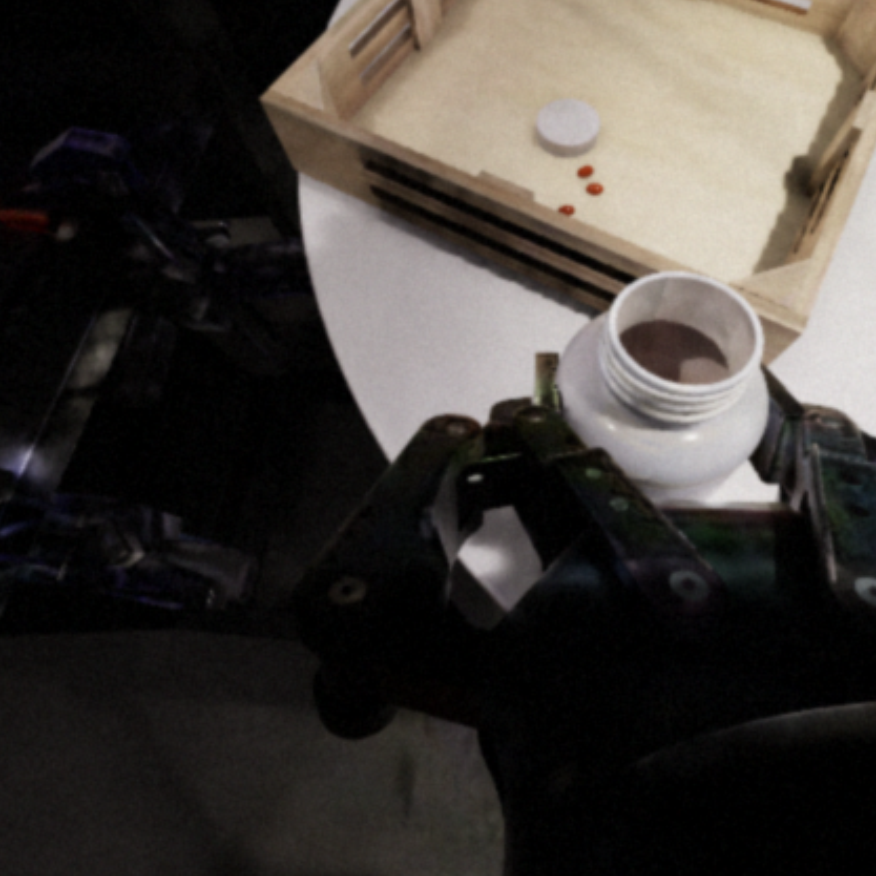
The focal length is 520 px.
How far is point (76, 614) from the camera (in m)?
0.865
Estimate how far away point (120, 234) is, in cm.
35.8
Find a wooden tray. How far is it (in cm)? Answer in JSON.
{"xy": [751, 209], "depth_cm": 30.9}
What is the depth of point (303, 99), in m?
0.281
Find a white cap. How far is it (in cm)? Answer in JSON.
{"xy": [557, 137], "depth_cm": 32.0}
